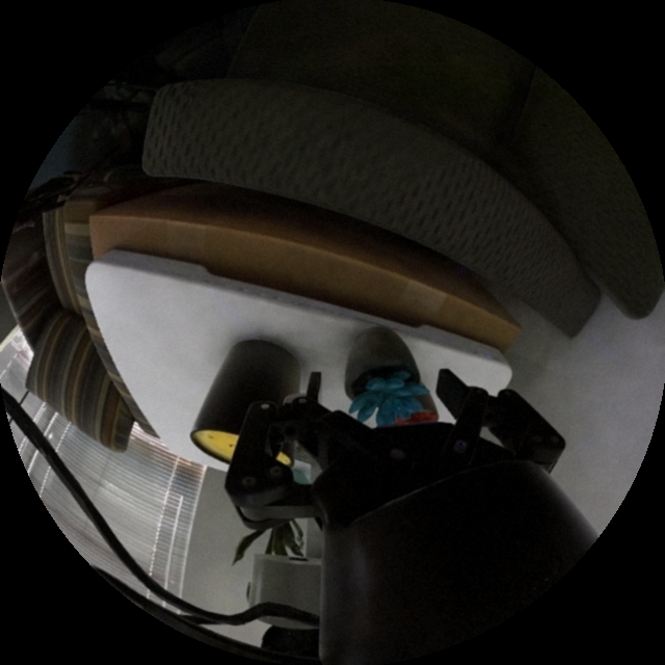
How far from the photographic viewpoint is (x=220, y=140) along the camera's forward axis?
0.142 meters

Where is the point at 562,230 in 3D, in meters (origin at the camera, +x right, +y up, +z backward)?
(0.326, 0.145, -0.187)

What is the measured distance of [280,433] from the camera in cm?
10.6

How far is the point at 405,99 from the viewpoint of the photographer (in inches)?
8.54

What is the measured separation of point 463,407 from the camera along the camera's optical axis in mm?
91

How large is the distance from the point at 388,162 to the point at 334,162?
4.6 centimetres

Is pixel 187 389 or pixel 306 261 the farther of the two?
pixel 187 389

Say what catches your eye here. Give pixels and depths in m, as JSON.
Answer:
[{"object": "blue succulent", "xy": [391, 362], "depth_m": 0.159}]

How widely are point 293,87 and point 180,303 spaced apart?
227 millimetres

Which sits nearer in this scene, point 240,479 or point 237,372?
point 240,479

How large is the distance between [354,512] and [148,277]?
24.2 cm

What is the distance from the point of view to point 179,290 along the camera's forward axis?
0.180 meters

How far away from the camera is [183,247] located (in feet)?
0.634

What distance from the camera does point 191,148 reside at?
0.143 m

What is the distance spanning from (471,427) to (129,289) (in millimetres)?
301

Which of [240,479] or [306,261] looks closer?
[240,479]

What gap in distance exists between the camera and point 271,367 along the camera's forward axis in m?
0.189

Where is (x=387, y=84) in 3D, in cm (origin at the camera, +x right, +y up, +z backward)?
(8.4, 38.3, -20.2)
